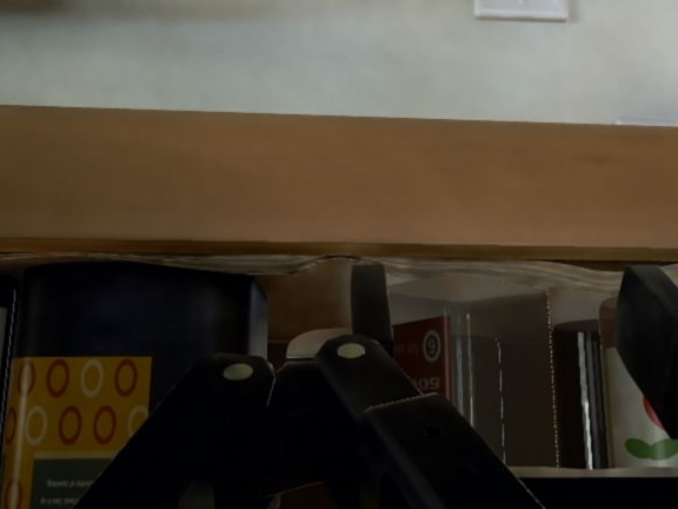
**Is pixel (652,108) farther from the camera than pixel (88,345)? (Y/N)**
Y.

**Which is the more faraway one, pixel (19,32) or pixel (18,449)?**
Pixel (19,32).

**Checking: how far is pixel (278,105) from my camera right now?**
About 0.564 m.

